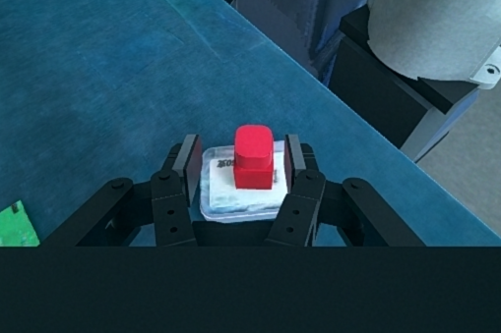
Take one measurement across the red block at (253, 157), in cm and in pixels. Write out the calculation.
Real span ~ 3.0 cm
Endpoints: (234, 157), (273, 157)
Span in pixels = 273 - 234 = 39 px
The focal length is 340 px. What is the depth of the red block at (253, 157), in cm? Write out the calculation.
Depth = focal length * real span / span in pixels = 340 * 3.0 / 39 = 26.2 cm
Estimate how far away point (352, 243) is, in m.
0.14
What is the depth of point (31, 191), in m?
0.33
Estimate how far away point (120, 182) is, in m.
0.14
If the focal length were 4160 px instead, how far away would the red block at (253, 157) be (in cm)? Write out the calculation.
Depth = focal length * real span / span in pixels = 4160 * 3.0 / 39 = 320.0 cm
